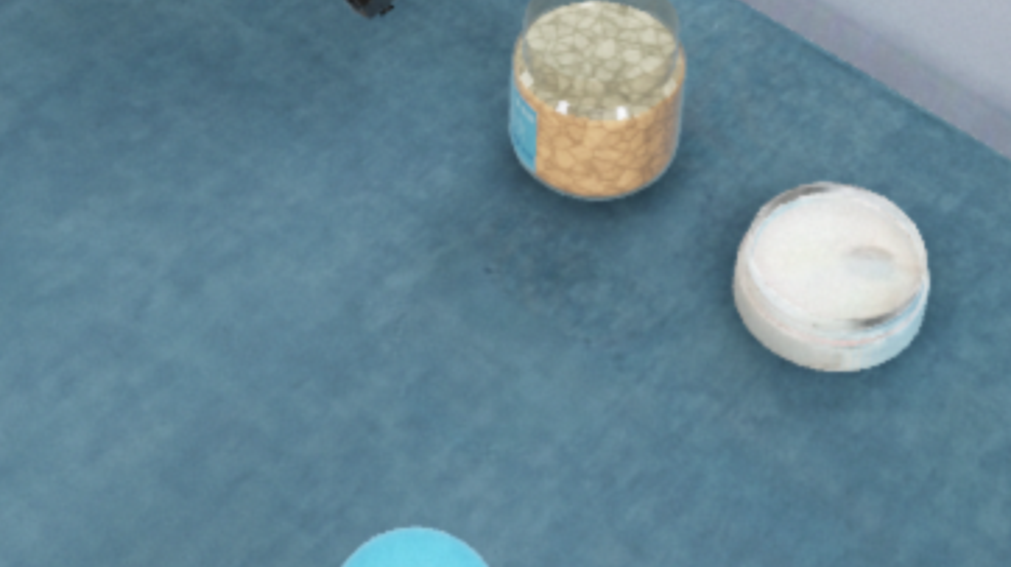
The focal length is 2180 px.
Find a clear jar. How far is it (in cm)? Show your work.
Location: (573, 65)
Edges: (511, 82), (683, 89)
Size in the image = sqrt((683 - 511)**2 + (89 - 82)**2) = 172 px
Real size ~ 6.6 cm
Distance from the camera = focal length * real size / size in the image = 2180 * 6.6 / 172 = 83.7 cm
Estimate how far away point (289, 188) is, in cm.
87.2
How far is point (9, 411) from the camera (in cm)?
79.9
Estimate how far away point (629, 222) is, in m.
0.857
